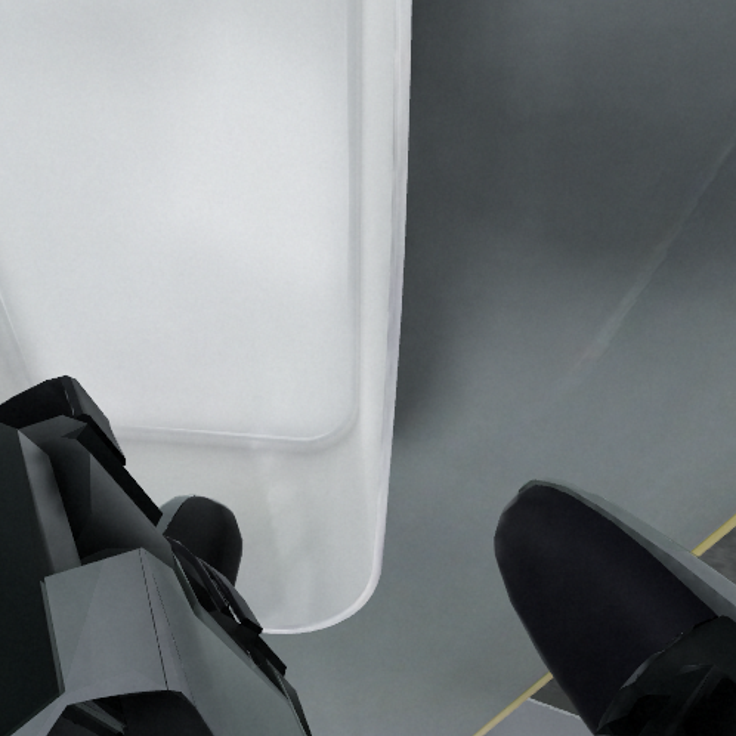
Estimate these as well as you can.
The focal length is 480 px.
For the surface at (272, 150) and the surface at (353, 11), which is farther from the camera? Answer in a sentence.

Looking at the surface at (272, 150) and the surface at (353, 11), the one further back is the surface at (272, 150).

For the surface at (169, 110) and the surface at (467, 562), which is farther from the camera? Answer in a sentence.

Looking at the surface at (169, 110) and the surface at (467, 562), the one further back is the surface at (467, 562).

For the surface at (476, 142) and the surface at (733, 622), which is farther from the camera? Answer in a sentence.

Looking at the surface at (476, 142) and the surface at (733, 622), the one further back is the surface at (476, 142).

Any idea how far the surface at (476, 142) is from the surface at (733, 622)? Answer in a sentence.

The straight-line distance between the surface at (476, 142) and the surface at (733, 622) is 15.7 centimeters.

